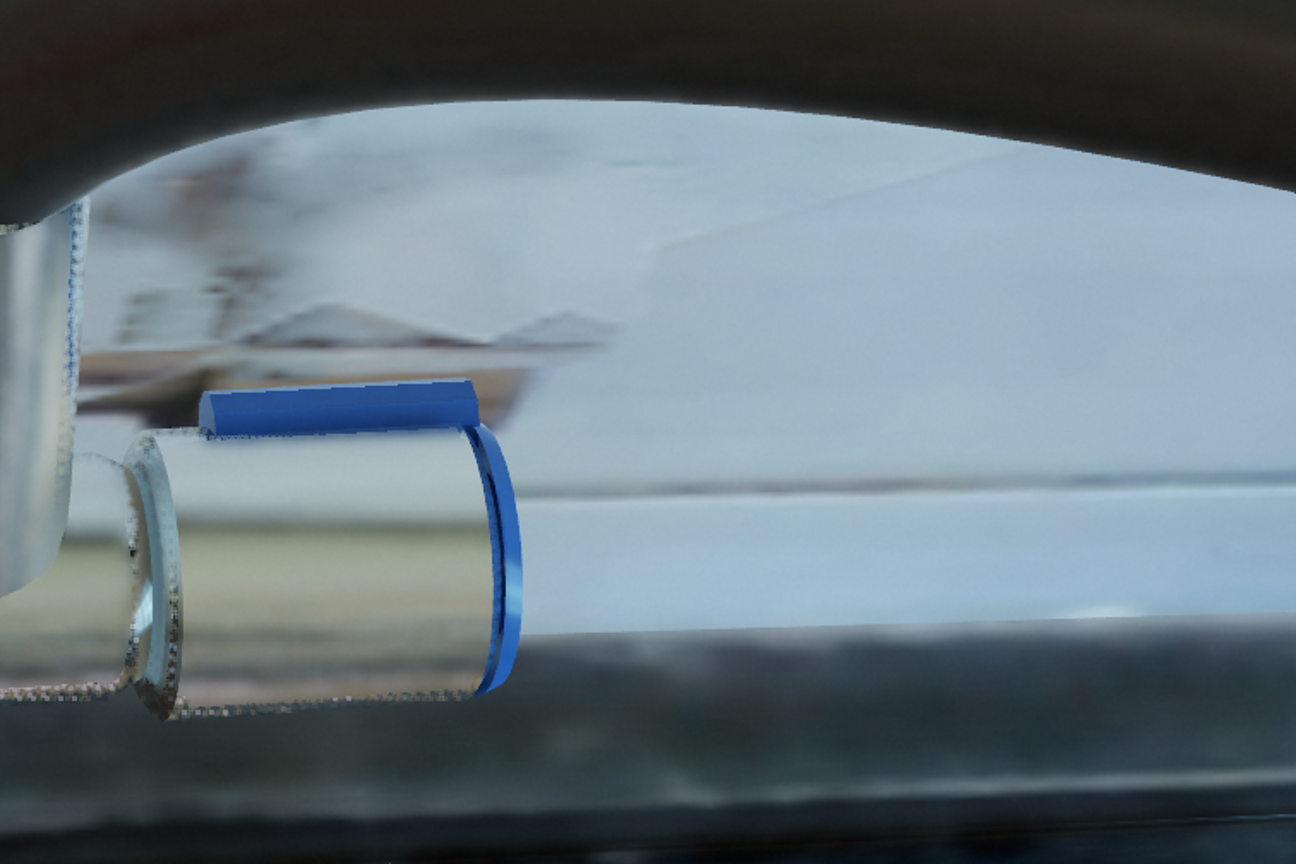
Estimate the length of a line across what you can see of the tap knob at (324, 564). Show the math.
Real size ≈ 2.7 cm
Edges: (315, 385), (332, 709)
Apparent size = sqrt((332 - 315)^2 + (709 - 385)^2) = 324 px
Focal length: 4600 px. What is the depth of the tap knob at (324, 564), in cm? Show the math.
Distance from the camera = focal length * real size / apparent size = 4600 * 2.7 / 324 = 38.3 cm
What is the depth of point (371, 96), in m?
0.34
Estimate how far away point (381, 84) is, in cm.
33.3
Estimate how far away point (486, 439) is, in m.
0.39
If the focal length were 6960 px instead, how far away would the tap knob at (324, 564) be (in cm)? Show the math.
Distance from the camera = focal length * real size / apparent size = 6960 * 2.7 / 324 = 58.0 cm
